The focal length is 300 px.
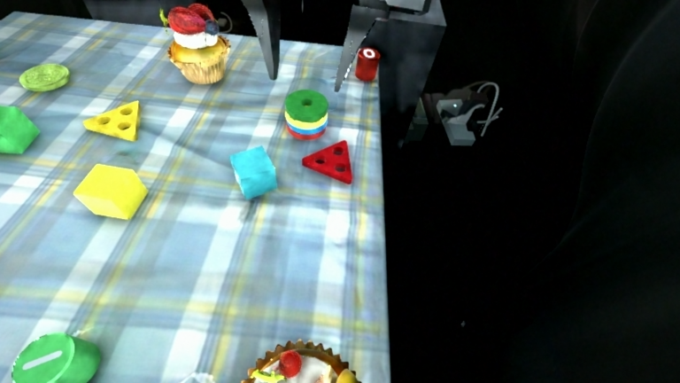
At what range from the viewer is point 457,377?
81.9 centimetres

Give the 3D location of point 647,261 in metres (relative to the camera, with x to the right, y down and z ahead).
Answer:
(0.376, 0.086, 0.365)

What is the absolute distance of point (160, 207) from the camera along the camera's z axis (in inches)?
10.06

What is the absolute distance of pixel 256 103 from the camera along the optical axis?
0.35 m

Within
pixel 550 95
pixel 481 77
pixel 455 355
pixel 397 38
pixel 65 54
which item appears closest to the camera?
pixel 65 54

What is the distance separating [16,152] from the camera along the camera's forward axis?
0.893 feet

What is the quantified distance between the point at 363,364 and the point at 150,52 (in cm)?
43.3

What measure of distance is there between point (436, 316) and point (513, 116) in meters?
1.22

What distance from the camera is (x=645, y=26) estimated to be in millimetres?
403

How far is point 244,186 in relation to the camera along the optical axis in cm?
25.3

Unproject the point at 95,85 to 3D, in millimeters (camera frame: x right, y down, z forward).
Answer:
(-277, -120, 338)

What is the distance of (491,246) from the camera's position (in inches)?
44.58

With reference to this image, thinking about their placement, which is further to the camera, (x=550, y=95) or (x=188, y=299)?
(x=550, y=95)

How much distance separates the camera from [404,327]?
932mm

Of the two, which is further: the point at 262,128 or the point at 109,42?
the point at 109,42

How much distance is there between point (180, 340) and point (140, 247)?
0.267 feet

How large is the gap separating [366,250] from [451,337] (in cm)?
77.9
